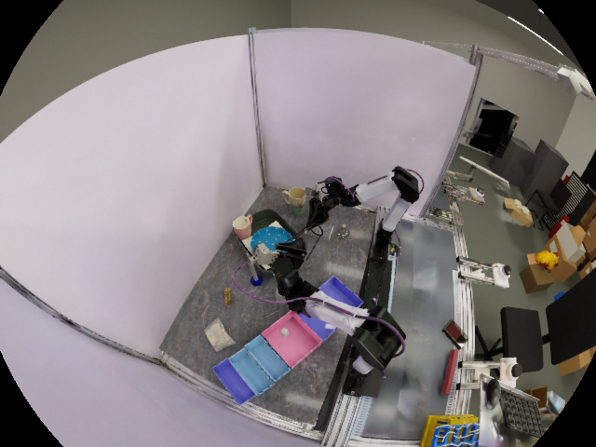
How far is the light blue box at (x=266, y=351) located from the blue rack at (x=445, y=426)?
a: 728 millimetres b: 1039 millimetres
a: 728 millimetres
How far is the pink mug at (x=241, y=224) located from the cream bag at (x=222, y=336)?
a: 260 millimetres b: 179 millimetres c: 550 millimetres d: 378 millimetres
c: 550 millimetres
How far is the narrow blue box at (x=229, y=379) located from the glass casket at (x=459, y=342)?
a: 950 millimetres b: 1348 millimetres c: 1912 millimetres
a: 950 millimetres
How far is the pink box at (x=291, y=347) located from the point at (x=384, y=237)?
a: 4498 millimetres b: 612 millimetres c: 1190 millimetres d: 2314 millimetres
b: 612 millimetres
